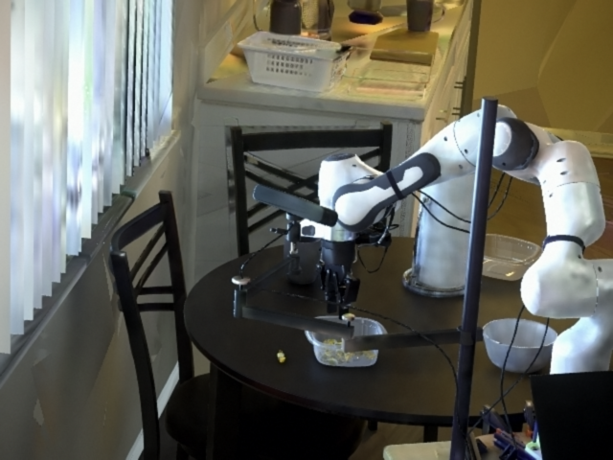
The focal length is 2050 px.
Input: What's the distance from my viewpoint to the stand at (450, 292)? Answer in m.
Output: 4.8 m
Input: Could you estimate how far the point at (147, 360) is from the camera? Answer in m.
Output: 4.7 m
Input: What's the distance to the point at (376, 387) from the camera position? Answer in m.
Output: 4.3 m
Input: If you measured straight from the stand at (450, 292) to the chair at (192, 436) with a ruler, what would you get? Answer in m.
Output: 0.7 m
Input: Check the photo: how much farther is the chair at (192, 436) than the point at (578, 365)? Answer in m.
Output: 0.8 m
